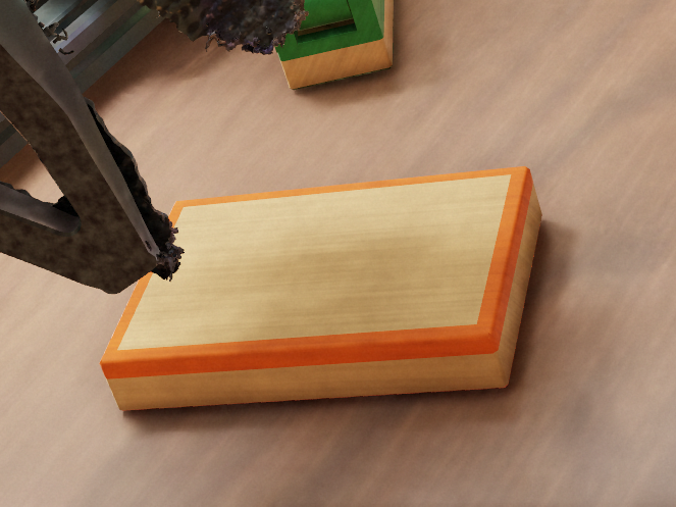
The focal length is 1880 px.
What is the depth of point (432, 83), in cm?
53.7
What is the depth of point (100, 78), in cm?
59.8
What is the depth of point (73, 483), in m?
0.429
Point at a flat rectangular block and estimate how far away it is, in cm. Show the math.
Location: (377, 322)
Edges: (128, 300), (530, 276)
Span in the image = sqrt((530 - 128)^2 + (300 - 276)^2) = 403 px
True span: about 9.8 cm
Distance from the camera = focal length * true span / span in the image = 1880 * 9.8 / 403 = 45.7 cm
